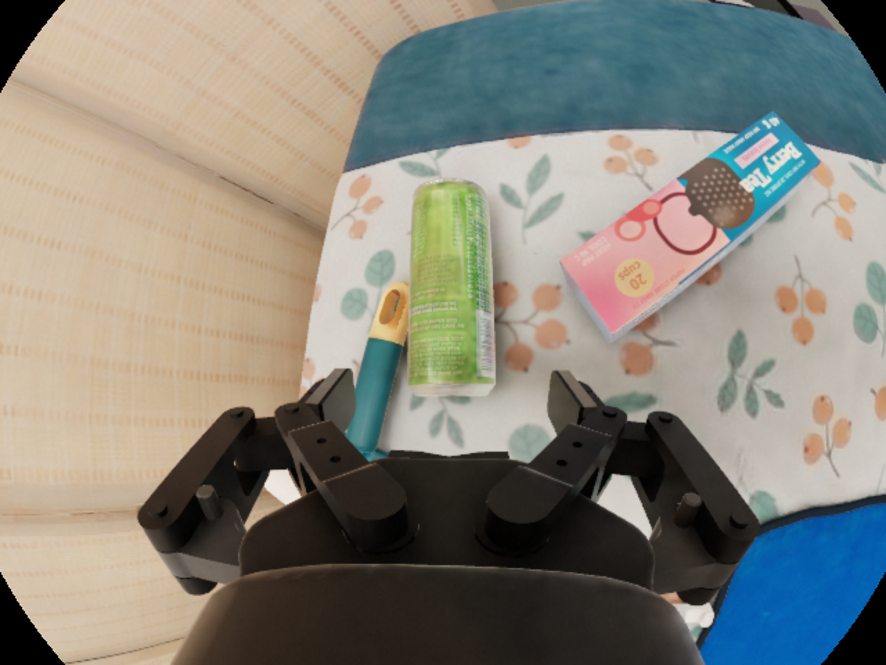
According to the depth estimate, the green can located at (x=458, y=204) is 0.216m from the camera.
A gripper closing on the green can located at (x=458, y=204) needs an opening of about 0.054m.
